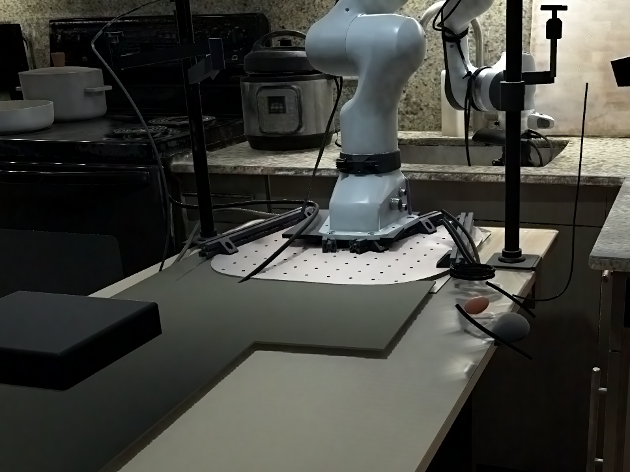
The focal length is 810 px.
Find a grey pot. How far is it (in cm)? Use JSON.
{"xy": [66, 94], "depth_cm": 235.4}
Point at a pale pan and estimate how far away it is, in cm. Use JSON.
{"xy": [14, 116], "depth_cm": 213.5}
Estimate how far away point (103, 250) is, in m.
2.086
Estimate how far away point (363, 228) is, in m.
1.504
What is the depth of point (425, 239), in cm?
157.1
